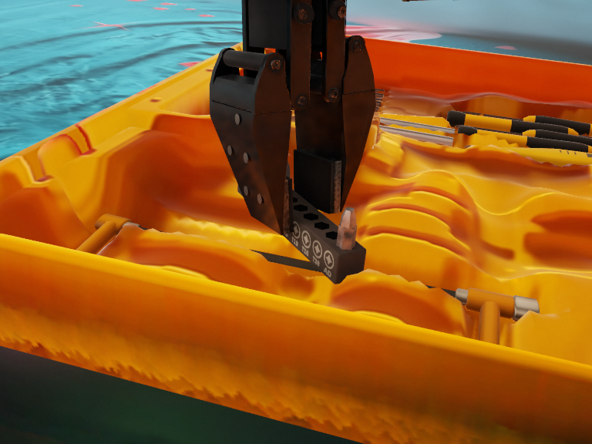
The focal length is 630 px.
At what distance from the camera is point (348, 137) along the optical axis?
228 mm

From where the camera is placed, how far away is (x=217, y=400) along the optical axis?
0.584 feet

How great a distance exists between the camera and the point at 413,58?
1.538 feet

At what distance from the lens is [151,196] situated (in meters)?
0.259

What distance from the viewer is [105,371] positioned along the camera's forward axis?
18.6cm

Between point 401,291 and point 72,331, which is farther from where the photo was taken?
point 401,291

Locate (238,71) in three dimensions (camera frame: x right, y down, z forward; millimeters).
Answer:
(-22, -57, 238)

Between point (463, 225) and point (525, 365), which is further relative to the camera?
point (463, 225)

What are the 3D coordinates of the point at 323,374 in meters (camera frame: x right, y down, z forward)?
(0.007, 0.038, 0.160)

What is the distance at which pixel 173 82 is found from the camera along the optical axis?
0.331m

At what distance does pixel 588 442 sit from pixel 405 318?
0.062 metres

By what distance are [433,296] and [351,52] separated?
88 mm

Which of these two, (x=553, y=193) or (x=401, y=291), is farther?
(x=553, y=193)

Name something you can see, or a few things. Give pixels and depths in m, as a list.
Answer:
- bit holder (346,257): 0.214 m

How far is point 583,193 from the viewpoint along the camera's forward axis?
31.0 centimetres

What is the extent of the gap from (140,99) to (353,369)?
0.636 feet

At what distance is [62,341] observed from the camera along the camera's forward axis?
0.602ft

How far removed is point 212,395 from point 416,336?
0.063 m
